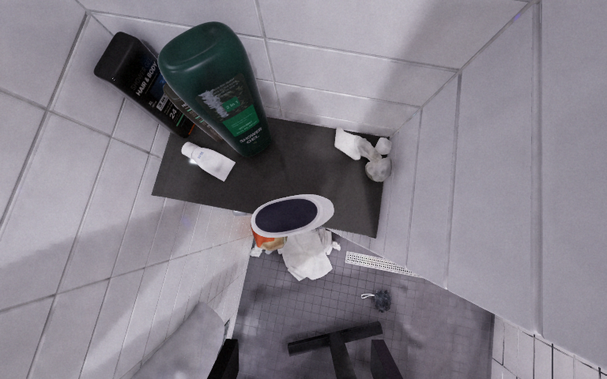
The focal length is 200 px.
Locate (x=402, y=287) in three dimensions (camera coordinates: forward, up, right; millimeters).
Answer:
(1223, -613, 618)

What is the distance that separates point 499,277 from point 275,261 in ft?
4.054

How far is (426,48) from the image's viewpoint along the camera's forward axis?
204 millimetres

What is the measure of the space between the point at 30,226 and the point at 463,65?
521 mm

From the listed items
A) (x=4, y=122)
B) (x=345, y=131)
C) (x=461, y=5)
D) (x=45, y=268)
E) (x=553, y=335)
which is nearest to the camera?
(x=553, y=335)

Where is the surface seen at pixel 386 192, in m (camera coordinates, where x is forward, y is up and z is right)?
(0.375, -0.005, 0.158)

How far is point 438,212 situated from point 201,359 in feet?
2.107

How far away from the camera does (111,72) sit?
9.59 inches

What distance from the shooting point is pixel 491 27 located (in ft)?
0.570

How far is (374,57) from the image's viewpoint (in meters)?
0.227

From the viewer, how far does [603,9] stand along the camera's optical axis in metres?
0.110

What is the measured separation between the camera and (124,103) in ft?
1.005

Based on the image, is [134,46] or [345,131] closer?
[134,46]

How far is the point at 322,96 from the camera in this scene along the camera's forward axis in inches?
12.42

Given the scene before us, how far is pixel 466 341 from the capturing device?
1.178 m

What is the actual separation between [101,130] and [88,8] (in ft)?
0.474

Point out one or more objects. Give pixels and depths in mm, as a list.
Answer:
- dark green bottle (207, 79): 188 mm
- white rag (326, 245): 1232 mm
- dark bath puff (384, 303): 1134 mm
- white tube (217, 168): 385 mm

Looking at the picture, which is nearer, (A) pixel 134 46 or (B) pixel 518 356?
(A) pixel 134 46
